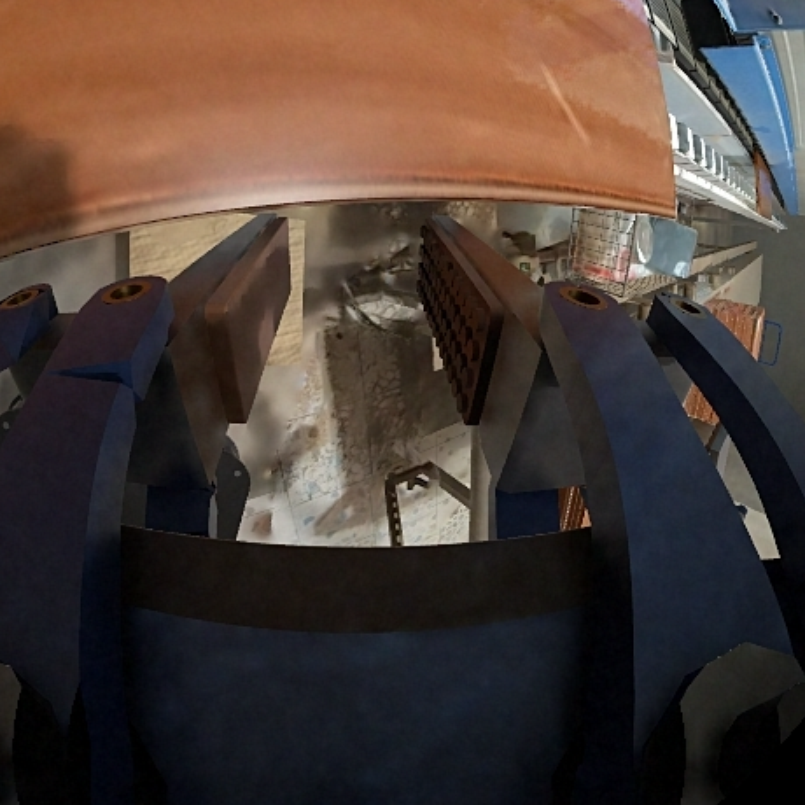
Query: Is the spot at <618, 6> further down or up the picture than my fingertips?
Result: Up
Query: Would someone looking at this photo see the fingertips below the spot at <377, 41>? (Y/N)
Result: Y
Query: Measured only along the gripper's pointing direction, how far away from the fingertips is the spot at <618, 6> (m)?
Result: 0.071 metres
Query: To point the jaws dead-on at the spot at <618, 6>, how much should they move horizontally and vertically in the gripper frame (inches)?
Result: Right 4.7 inches, then up 4.3 inches
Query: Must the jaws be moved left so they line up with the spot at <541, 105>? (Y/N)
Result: N
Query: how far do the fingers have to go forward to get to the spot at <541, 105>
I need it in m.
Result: 0.016 metres
